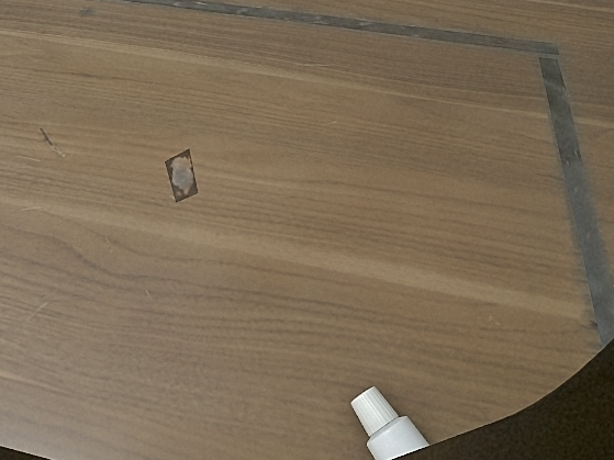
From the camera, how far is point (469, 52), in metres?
0.465m

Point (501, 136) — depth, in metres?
0.405m

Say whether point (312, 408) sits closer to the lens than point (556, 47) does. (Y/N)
Y

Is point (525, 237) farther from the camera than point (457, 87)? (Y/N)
N

